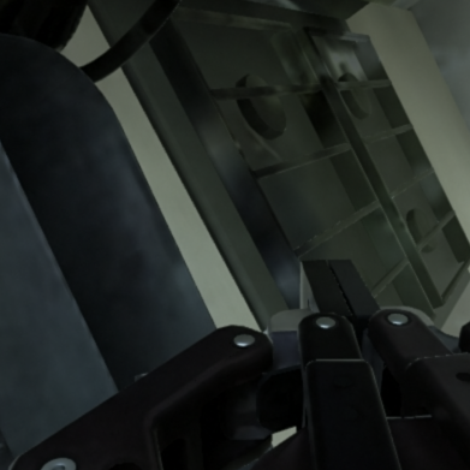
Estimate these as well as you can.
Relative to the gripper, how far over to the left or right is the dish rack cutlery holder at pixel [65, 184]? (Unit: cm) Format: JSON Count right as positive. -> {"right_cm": -11.1}
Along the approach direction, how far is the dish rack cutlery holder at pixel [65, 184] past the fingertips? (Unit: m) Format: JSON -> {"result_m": 0.180}
